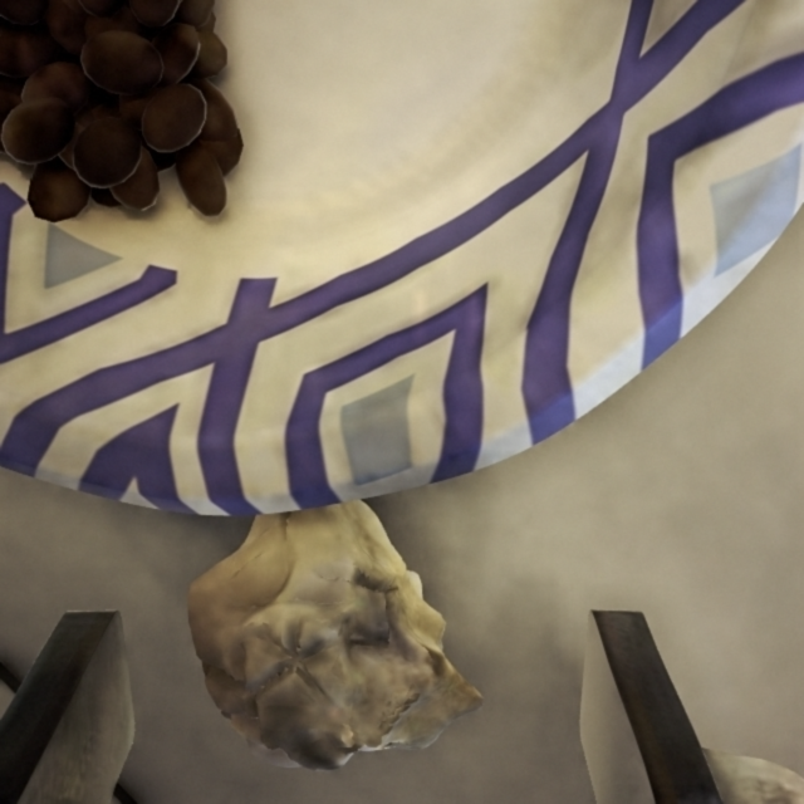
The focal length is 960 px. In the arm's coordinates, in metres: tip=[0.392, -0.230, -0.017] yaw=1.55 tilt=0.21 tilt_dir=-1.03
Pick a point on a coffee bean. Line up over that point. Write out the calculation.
Coffee bean: at (93, 152)
Spot straight below the gripper: (387, 555)
Error right in the picture ~ -0.036 m
Error up in the picture ~ 0.067 m
Picture right, in the arm's axes = (cos(yaw), sin(yaw)) = (cos(1.55), sin(1.55)) = (0.021, 1.000)
Picture up, in the arm's axes = (-sin(yaw), cos(yaw)) = (-1.000, 0.021)
Move = error right * picture right + error up * picture up = -0.036 * (0.021, 1.000) + 0.067 * (-1.000, 0.021) = (-0.068, -0.035) m
Goal = tip + move = (0.392, -0.230) + (-0.068, -0.035) = (0.324, -0.265) m
Length of the move = sqrt((-0.068)**2 + (-0.035)**2) = 0.076 m
Lined up before the move (within 0.02 m)? 0.076 >= 0.02, so no
